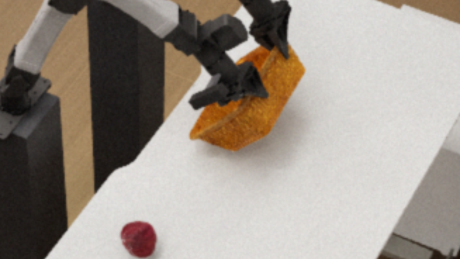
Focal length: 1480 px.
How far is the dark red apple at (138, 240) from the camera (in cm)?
308.3
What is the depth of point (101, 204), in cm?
317.5
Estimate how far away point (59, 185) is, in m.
3.429
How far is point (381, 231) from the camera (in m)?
3.183
